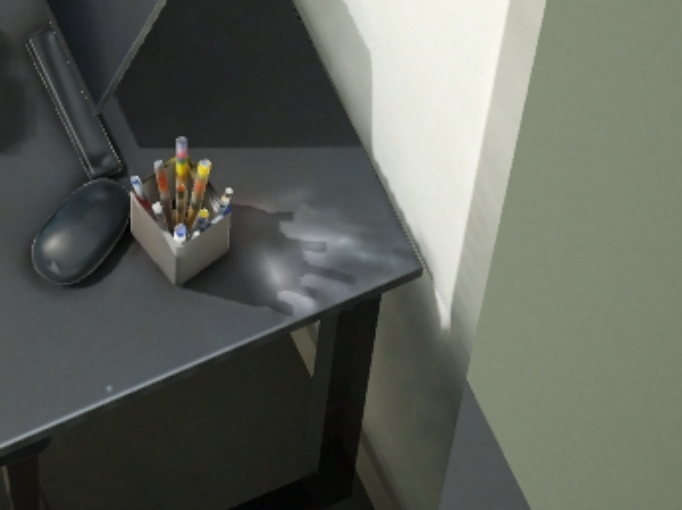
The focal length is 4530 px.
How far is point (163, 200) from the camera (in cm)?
438.3
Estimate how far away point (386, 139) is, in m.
4.406
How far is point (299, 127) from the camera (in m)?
4.487
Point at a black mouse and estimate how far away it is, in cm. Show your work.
Pixel: (91, 214)
Endpoints: (44, 276), (120, 185)
Size in pixels = sqrt((120 - 44)**2 + (276 - 185)**2) = 119 px
Physical size ~ 12.0 cm
Distance from the camera = focal length * physical size / size in pixels = 4530 * 12.0 / 119 = 456.8 cm
